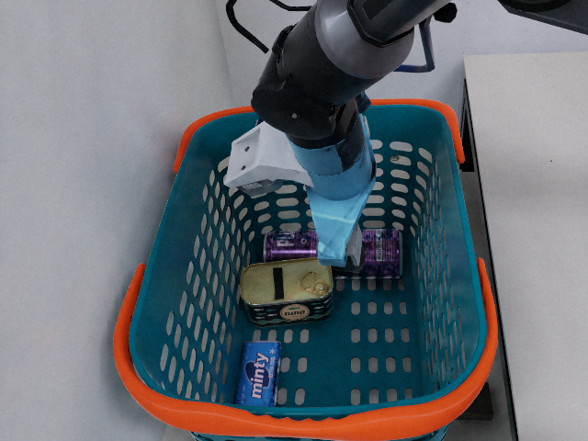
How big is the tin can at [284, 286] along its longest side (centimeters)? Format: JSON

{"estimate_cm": 10.0}

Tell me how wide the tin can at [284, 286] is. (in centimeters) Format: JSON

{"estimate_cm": 7.1}

